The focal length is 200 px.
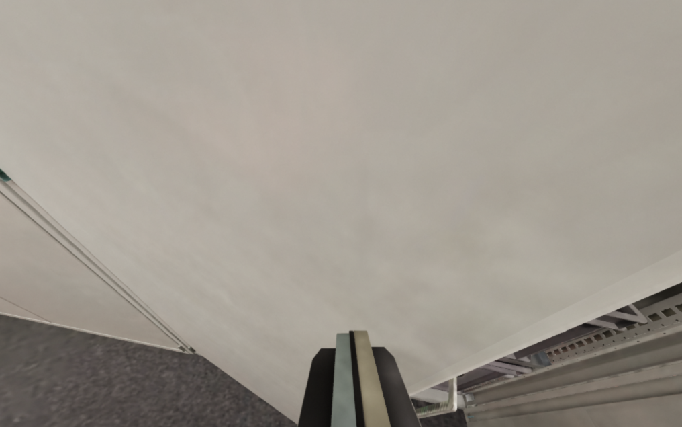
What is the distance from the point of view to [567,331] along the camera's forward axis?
0.48 meters

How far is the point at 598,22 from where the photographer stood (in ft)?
0.08

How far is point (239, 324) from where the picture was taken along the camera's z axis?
21.1 cm

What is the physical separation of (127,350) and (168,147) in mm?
1402

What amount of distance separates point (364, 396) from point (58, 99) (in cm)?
18.3

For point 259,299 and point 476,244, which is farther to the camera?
point 259,299

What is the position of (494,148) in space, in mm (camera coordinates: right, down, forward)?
(28, -12, 37)

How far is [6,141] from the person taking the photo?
192mm

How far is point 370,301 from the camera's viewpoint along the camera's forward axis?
82 millimetres

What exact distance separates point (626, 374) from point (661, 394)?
0.04 metres

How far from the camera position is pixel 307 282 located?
3.78 inches

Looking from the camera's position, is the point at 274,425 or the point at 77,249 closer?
the point at 77,249

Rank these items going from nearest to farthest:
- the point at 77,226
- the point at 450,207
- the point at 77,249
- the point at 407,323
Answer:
the point at 450,207, the point at 407,323, the point at 77,226, the point at 77,249

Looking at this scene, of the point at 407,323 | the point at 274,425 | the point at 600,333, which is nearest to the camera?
the point at 407,323

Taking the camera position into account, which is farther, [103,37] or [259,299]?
[259,299]

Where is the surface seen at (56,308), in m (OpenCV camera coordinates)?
(-1.078, 0.360, 0.751)

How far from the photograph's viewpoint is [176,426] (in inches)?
30.17

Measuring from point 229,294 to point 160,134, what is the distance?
0.13m

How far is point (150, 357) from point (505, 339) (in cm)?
139.7

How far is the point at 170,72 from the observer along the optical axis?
0.194 feet

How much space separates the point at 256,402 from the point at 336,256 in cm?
116.5

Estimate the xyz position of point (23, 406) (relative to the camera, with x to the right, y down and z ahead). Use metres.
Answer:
(-1.200, 0.731, 0.750)

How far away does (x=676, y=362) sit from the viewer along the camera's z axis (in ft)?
1.32
